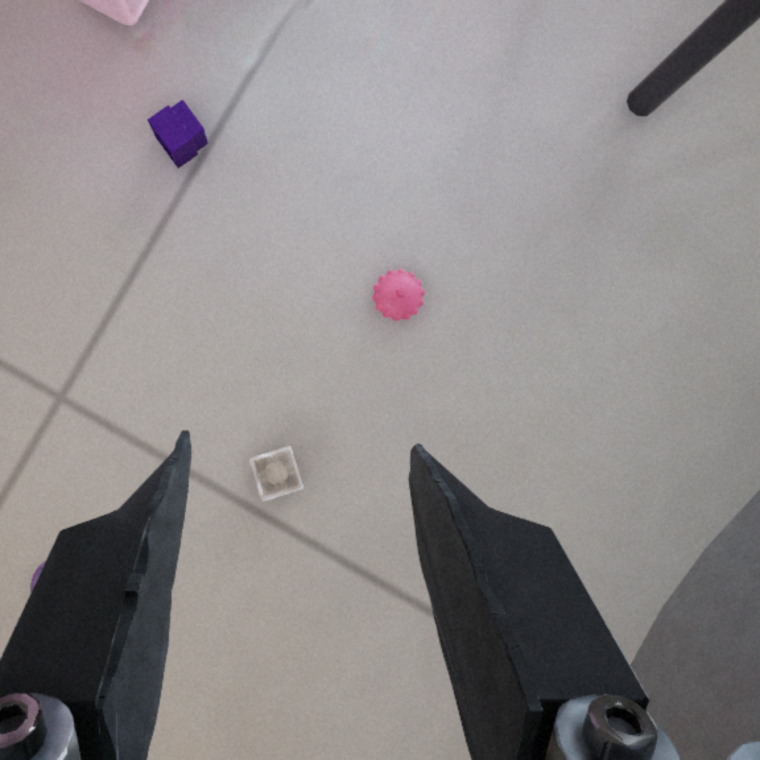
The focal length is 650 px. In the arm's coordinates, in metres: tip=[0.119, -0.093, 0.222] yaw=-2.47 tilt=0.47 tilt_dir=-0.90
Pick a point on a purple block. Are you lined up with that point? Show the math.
Purple block: at (181, 123)
Where the gripper would land: (288, 423)
Error right in the picture ≈ -0.052 m
Error up in the picture ≈ 0.148 m
Picture right, in the arm's axes = (cos(yaw), sin(yaw)) = (cos(-2.47), sin(-2.47)) = (-0.783, -0.622)
Picture up, in the arm's axes = (-sin(yaw), cos(yaw)) = (0.622, -0.783)
Move = error right × picture right + error up × picture up = -0.052 × (-0.783, -0.622) + 0.148 × (0.622, -0.783) = (0.133, -0.084) m
New position = tip + move = (0.119, -0.093) + (0.133, -0.084) = (0.252, -0.177) m
Distance to move = √(0.133² + (-0.084)²) = 0.157 m
Lined up (within 0.02 m)? 0.157 ≥ 0.02, so no
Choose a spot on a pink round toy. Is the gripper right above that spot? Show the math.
Pink round toy: at (403, 297)
Where the gripper would land: (288, 423)
Error right in the picture ≈ 0.058 m
Error up in the picture ≈ 0.063 m
Picture right, in the arm's axes = (cos(yaw), sin(yaw)) = (cos(-2.47), sin(-2.47)) = (-0.783, -0.622)
Picture up, in the arm's axes = (-sin(yaw), cos(yaw)) = (0.622, -0.783)
Move = error right × picture right + error up × picture up = 0.058 × (-0.783, -0.622) + 0.063 × (0.622, -0.783) = (-0.006, -0.085) m
New position = tip + move = (0.119, -0.093) + (-0.006, -0.085) = (0.113, -0.178) m
Distance to move = √((-0.006)² + (-0.085)²) = 0.085 m
Lined up (within 0.02 m)? 0.085 ≥ 0.02, so no
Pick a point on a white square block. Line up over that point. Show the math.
White square block: at (273, 476)
Where the gripper would land: (288, 423)
Error right in the picture ≈ -0.008 m
Error up in the picture ≈ -0.026 m
Picture right, in the arm's axes = (cos(yaw), sin(yaw)) = (cos(-2.47), sin(-2.47)) = (-0.783, -0.622)
Picture up, in the arm's axes = (-sin(yaw), cos(yaw)) = (0.622, -0.783)
Move = error right × picture right + error up × picture up = -0.008 × (-0.783, -0.622) + (-0.026) × (0.622, -0.783) = (-0.010, 0.025) m
New position = tip + move = (0.119, -0.093) + (-0.010, 0.025) = (0.109, -0.068) m
Distance to move = √((-0.010)² + 0.025²) = 0.027 m
Lined up already (within 0.02 m)? 0.027 ≥ 0.02, so no
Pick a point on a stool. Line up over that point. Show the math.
Stool: at (643, 102)
Where the gripper would land: (288, 423)
Error right in the picture ≈ 0.180 m
Error up in the picture ≈ 0.162 m
Picture right, in the arm's axes = (cos(yaw), sin(yaw)) = (cos(-2.47), sin(-2.47)) = (-0.783, -0.622)
Picture up, in the arm's axes = (-sin(yaw), cos(yaw)) = (0.622, -0.783)
Move = error right × picture right + error up × picture up = 0.180 × (-0.783, -0.622) + 0.162 × (0.622, -0.783) = (-0.040, -0.239) m
New position = tip + move = (0.119, -0.093) + (-0.040, -0.239) = (0.079, -0.332) m
Distance to move = √((-0.040)² + (-0.239)²) = 0.242 m
Lined up already (within 0.02 m)? 0.242 ≥ 0.02, so no
